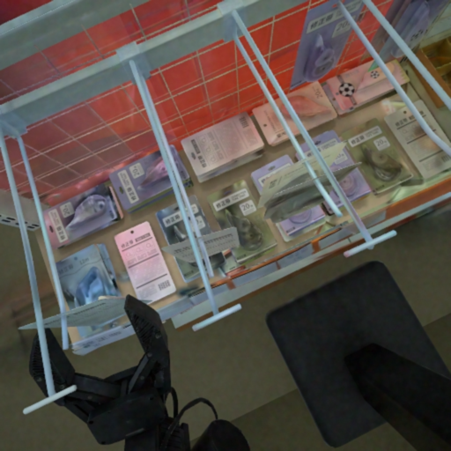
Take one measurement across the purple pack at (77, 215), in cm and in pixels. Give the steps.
Actual size ≈ 8.8 cm
Endpoints: (69, 198), (87, 233)
Size in pixels = sqrt((87 - 69)^2 + (233 - 198)^2) = 39 px
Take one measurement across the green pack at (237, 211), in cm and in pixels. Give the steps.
Actual size ≈ 14.9 cm
Endpoints: (225, 187), (258, 254)
Size in pixels = sqrt((258 - 225)^2 + (254 - 187)^2) = 75 px
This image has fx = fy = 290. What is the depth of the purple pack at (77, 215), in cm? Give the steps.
Distance from the camera = focal length * actual size / size in pixels = 290 * 8.8 / 39 = 65.4 cm
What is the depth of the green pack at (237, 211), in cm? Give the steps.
Distance from the camera = focal length * actual size / size in pixels = 290 * 14.9 / 75 = 57.6 cm
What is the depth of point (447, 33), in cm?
63.0
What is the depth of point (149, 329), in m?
0.324
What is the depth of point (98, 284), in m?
0.582
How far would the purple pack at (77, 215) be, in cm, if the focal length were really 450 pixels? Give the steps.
Distance from the camera = focal length * actual size / size in pixels = 450 * 8.8 / 39 = 101.5 cm
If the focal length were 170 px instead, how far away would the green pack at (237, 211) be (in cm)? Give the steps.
Distance from the camera = focal length * actual size / size in pixels = 170 * 14.9 / 75 = 33.8 cm
